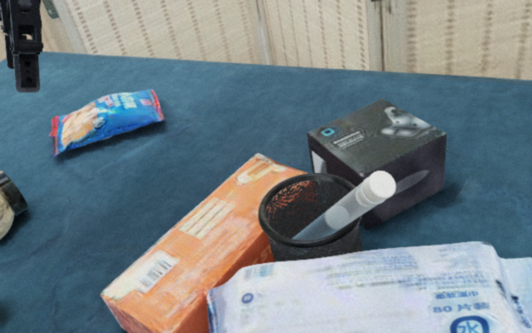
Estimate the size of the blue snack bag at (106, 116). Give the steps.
Physical size ≈ 17.6 cm
Edges: (49, 136), (157, 100)
Size in the image = sqrt((157 - 49)^2 + (136 - 100)^2) = 114 px
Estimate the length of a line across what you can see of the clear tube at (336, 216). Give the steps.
Physical size ≈ 1.8 cm
Edges: (330, 208), (344, 226)
Size in the image = sqrt((344 - 330)^2 + (226 - 208)^2) = 23 px
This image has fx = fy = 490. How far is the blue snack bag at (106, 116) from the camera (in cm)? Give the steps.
Depth = focal length * physical size / size in the image = 490 * 17.6 / 114 = 75.6 cm
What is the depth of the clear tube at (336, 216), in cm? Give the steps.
Depth = focal length * physical size / size in the image = 490 * 1.8 / 23 = 38.3 cm
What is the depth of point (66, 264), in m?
0.554
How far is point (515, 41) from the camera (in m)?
0.822
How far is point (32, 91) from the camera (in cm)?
49.8
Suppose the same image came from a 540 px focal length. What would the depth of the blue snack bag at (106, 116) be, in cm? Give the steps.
Depth = focal length * physical size / size in the image = 540 * 17.6 / 114 = 83.4 cm
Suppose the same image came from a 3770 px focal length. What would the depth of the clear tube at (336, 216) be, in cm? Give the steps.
Depth = focal length * physical size / size in the image = 3770 * 1.8 / 23 = 295.0 cm
